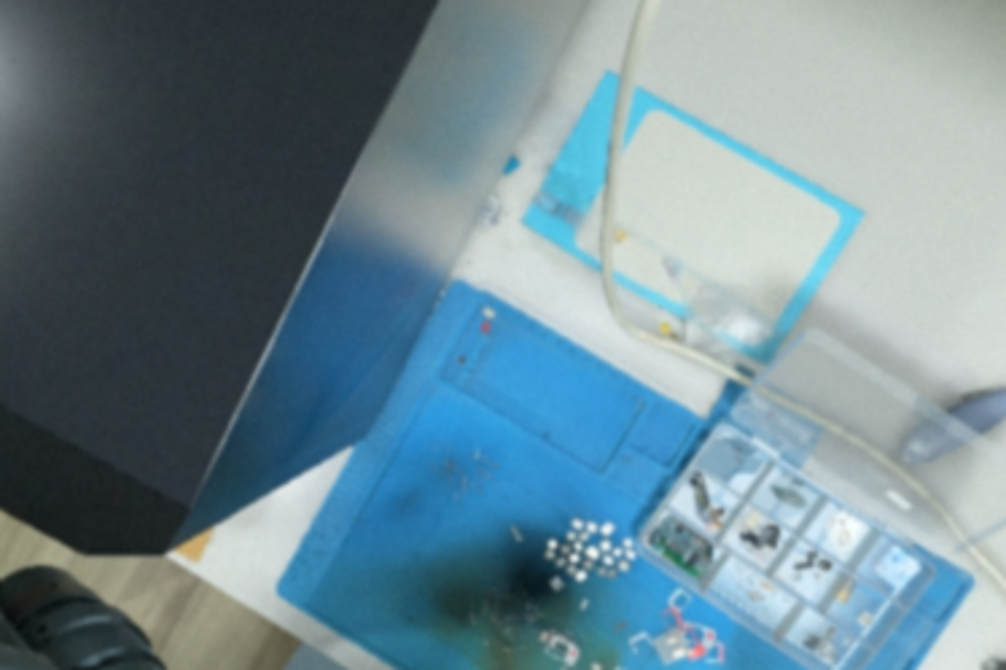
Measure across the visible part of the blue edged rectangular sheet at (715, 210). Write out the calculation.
Real span ~ 13.2 cm
Endpoints: (661, 306), (751, 148)
Apparent span = sqrt((751 - 661)**2 + (306 - 148)**2) = 182 px
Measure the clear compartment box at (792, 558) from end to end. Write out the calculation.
Real span ~ 19.3 cm
Endpoints: (676, 481), (895, 628)
Apparent span = sqrt((895 - 676)**2 + (628 - 481)**2) = 264 px
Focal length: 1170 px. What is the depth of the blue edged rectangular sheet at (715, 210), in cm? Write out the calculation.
Distance = focal length * real span / apparent span = 1170 * 13.2 / 182 = 84.9 cm
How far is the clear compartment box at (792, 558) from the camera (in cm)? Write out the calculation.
Distance = focal length * real span / apparent span = 1170 * 19.3 / 264 = 85.5 cm
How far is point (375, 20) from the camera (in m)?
0.478
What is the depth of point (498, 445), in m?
0.907
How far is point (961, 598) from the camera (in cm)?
86.7
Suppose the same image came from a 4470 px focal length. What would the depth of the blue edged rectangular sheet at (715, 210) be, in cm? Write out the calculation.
Distance = focal length * real span / apparent span = 4470 * 13.2 / 182 = 324.2 cm
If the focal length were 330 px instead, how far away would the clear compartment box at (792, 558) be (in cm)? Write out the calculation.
Distance = focal length * real span / apparent span = 330 * 19.3 / 264 = 24.1 cm
